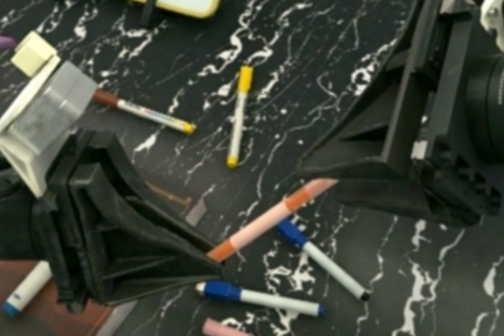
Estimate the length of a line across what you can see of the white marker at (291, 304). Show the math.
Physical span ≈ 7.3 cm
Opposite edges: (241, 295), (325, 311)
Span in the image = √((325 - 241)² + (311 - 295)²) = 86 px
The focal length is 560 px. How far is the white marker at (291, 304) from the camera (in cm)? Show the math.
Distance from the camera = focal length × physical span / span in the image = 560 × 7.3 / 86 = 47.5 cm
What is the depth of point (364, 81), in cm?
64.5
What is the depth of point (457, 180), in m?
0.276
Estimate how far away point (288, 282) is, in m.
0.498
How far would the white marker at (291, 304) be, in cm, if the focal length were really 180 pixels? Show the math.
Distance from the camera = focal length × physical span / span in the image = 180 × 7.3 / 86 = 15.3 cm
